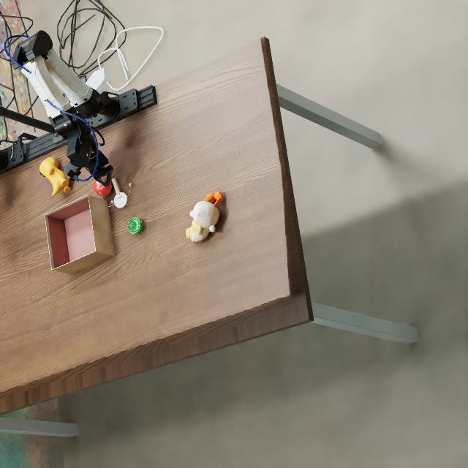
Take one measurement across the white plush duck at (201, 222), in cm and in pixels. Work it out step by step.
Real size ≈ 14.8 cm
Edge pixels: (197, 242), (209, 193)
Apparent size = √((209 - 197)² + (242 - 193)²) = 50 px
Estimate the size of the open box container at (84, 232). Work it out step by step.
Real size ≈ 21.7 cm
Edge pixels: (74, 201), (84, 269)
Apparent size = √((84 - 74)² + (269 - 201)²) = 69 px
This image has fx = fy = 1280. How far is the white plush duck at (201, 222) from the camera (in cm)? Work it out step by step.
Distance = focal length × real size / apparent size = 1280 × 14.8 / 50 = 378.9 cm
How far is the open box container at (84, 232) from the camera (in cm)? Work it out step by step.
Distance = focal length × real size / apparent size = 1280 × 21.7 / 69 = 402.6 cm
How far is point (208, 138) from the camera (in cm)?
387.1
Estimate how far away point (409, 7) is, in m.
4.44
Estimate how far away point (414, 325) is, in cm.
420.9
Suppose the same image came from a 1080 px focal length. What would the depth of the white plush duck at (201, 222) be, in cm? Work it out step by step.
Distance = focal length × real size / apparent size = 1080 × 14.8 / 50 = 319.7 cm
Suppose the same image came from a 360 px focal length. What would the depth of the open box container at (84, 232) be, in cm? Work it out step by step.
Distance = focal length × real size / apparent size = 360 × 21.7 / 69 = 113.2 cm
